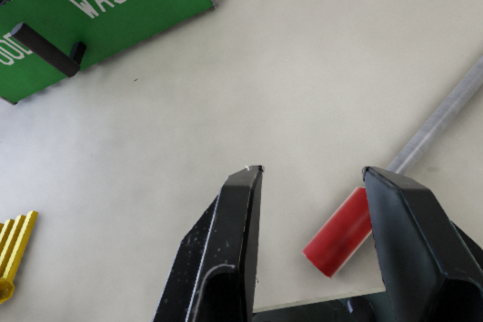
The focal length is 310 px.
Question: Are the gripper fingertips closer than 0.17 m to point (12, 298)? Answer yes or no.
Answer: no

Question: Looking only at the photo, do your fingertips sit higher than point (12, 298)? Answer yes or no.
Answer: yes

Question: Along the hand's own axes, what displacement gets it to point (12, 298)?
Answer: left by 0.203 m, down by 0.144 m, forward by 0.039 m

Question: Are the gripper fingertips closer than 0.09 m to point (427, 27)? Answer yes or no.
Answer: no

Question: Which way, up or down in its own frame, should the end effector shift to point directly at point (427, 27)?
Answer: up

